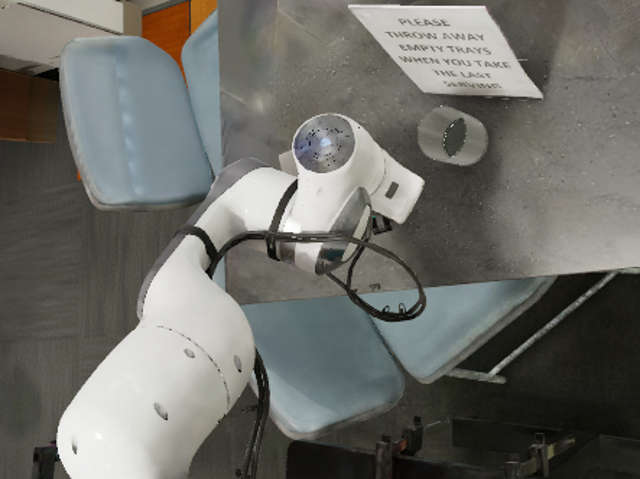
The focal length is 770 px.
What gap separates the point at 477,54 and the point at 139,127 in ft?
3.57

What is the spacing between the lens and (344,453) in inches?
49.53

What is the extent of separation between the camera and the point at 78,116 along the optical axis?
181.1 cm

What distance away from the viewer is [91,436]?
619 mm

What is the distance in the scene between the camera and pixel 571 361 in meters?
2.04

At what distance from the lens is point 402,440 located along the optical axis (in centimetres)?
123.3

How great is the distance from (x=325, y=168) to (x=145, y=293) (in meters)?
0.22

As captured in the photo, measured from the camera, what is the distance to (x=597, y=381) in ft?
6.58

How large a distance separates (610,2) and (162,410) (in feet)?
2.71

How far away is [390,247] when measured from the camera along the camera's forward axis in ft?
4.09

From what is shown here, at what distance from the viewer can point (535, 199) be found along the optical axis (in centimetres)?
111.0

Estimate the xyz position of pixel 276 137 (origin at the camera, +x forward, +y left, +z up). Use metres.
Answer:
(1.388, 0.077, 0.186)

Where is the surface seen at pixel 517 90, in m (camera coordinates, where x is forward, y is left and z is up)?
(1.099, -0.293, 0.220)
